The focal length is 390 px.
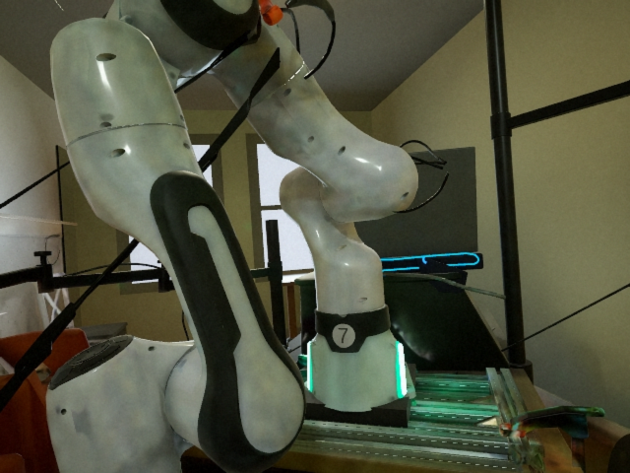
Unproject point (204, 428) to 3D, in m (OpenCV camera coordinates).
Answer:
(-0.085, 0.148, 0.300)

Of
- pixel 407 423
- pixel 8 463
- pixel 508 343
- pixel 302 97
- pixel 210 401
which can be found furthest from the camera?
pixel 8 463

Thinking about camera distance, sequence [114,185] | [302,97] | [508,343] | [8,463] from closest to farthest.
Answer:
[114,185] → [302,97] → [508,343] → [8,463]

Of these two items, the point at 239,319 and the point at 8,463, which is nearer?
the point at 239,319

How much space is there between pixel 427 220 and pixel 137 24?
0.70 metres

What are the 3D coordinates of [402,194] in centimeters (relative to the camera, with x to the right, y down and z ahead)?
(12.0, -5.8, 53.5)

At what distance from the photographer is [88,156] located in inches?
12.97

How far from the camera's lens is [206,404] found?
11.89 inches

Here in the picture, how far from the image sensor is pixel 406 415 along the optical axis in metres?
0.55

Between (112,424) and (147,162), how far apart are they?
21.3 centimetres

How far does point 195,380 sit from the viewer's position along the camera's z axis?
1.088ft

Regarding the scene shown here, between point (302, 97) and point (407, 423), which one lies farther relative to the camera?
point (407, 423)

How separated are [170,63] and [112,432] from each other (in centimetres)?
35.0

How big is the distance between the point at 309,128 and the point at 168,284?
1.687 feet

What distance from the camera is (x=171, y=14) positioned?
356mm

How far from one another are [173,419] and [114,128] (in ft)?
0.85

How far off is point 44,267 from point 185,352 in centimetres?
48.5

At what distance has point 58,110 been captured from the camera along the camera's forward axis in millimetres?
341

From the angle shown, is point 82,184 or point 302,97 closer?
point 82,184

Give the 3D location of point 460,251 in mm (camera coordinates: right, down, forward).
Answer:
(338, 35, 903)

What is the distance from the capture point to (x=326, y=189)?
57.4cm

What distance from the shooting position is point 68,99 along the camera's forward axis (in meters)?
0.33

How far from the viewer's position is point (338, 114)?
549 millimetres
